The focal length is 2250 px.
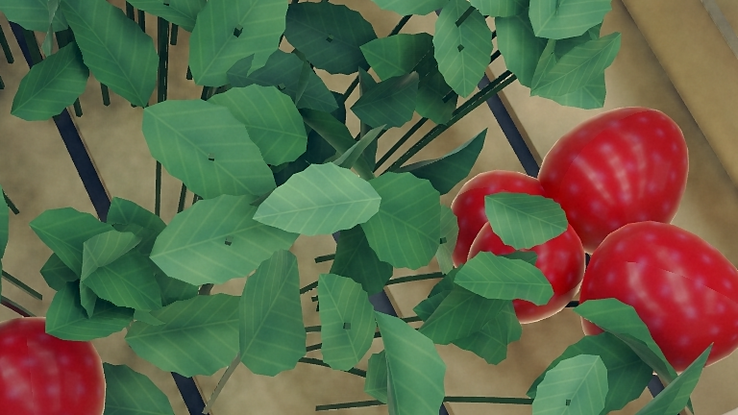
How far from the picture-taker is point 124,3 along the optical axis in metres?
0.839

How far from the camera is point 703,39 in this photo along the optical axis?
78.1 cm

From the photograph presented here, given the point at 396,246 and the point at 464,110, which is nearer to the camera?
the point at 396,246

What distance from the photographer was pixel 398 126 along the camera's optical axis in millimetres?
694

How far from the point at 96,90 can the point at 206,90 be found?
4.33 inches

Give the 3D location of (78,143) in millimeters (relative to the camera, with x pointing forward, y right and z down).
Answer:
(820, -106, -23)

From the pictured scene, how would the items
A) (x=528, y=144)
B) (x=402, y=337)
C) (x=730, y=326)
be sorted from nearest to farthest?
(x=402, y=337)
(x=730, y=326)
(x=528, y=144)

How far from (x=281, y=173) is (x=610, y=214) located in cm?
11.2

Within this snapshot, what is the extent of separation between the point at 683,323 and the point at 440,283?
0.075 metres

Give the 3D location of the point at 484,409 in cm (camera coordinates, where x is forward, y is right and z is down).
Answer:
(76.5, 3.9, 6.9)

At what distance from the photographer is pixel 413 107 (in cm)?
69.9

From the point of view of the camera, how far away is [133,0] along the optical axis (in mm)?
682

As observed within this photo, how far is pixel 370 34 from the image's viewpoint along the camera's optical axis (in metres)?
0.729

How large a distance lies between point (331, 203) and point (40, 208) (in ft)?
0.700

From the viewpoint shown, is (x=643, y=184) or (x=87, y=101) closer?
(x=643, y=184)

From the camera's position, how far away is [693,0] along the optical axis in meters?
0.777

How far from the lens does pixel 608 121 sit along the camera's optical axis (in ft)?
2.446

